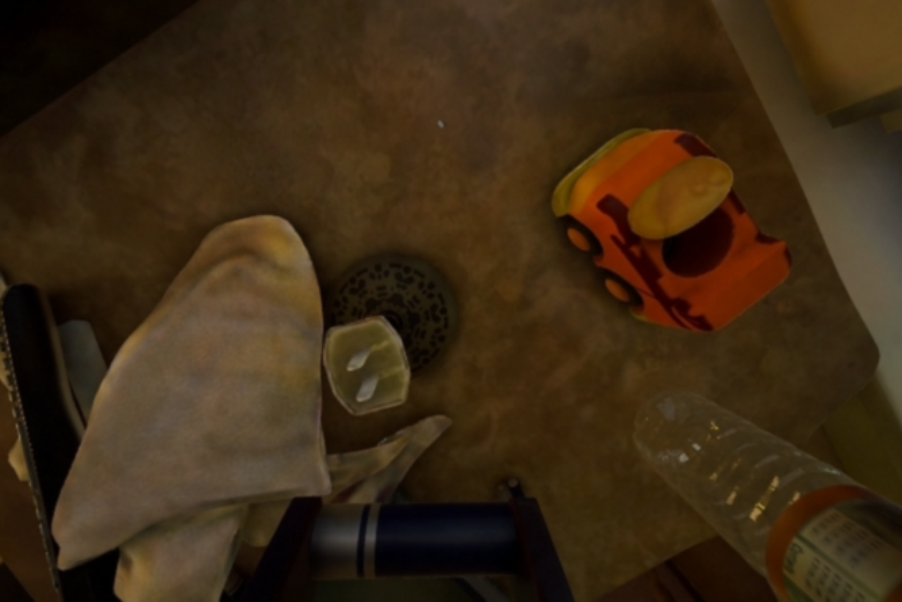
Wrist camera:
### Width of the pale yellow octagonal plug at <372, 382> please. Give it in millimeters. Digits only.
35

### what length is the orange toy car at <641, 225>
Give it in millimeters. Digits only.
120

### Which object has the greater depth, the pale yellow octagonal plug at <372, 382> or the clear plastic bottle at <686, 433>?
clear plastic bottle

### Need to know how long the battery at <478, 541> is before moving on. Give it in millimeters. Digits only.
47

